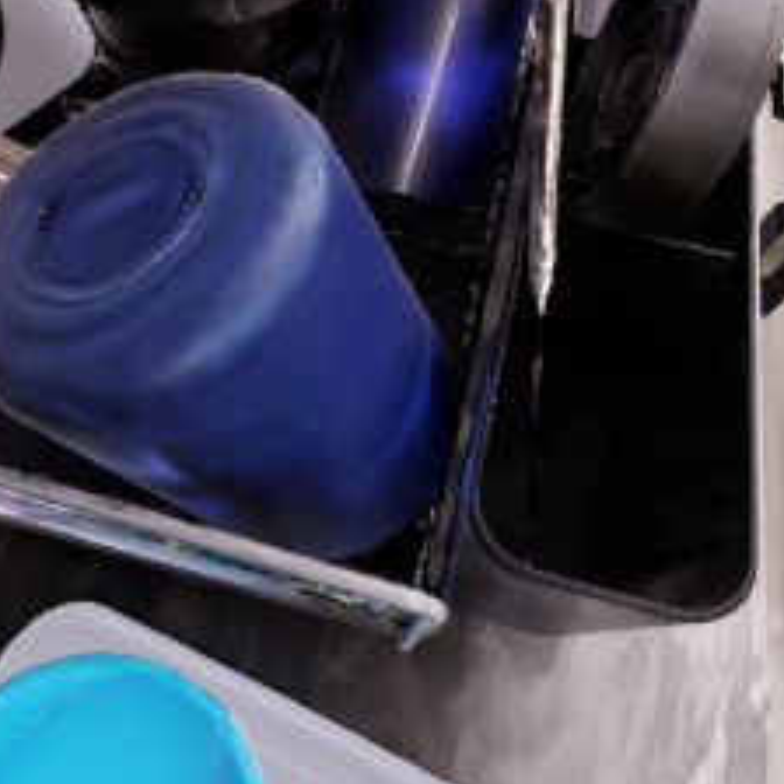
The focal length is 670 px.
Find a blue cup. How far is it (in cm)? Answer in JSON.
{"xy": [180, 243], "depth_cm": 12.3}
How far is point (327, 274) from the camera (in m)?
0.129
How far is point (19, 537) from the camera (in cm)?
29.1
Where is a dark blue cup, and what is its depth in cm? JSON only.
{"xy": [449, 61], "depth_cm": 22.4}
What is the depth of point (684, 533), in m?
0.171
